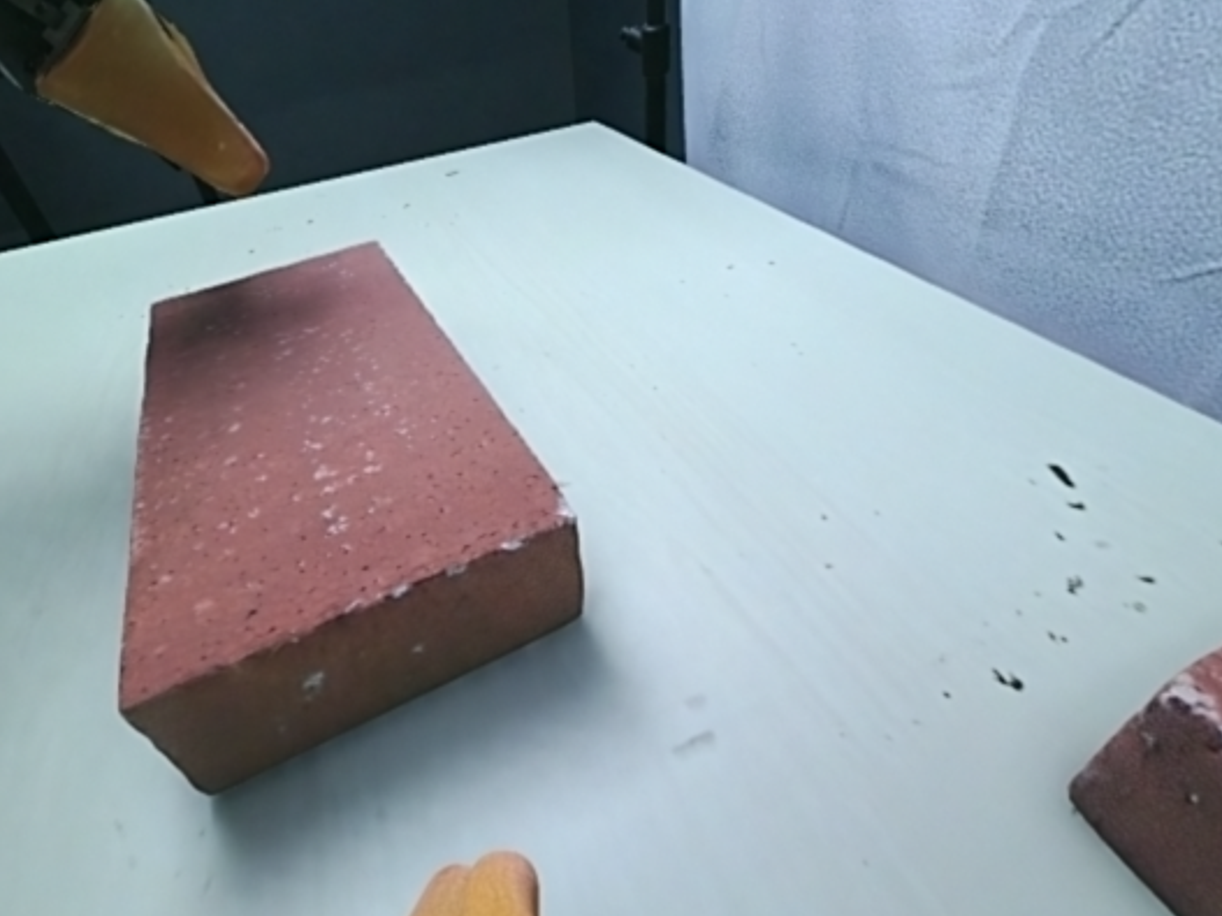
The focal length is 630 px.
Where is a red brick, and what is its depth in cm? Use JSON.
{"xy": [323, 525], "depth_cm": 18.1}
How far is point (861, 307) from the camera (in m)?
0.329
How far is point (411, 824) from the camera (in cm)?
16.3
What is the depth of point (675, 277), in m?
0.379
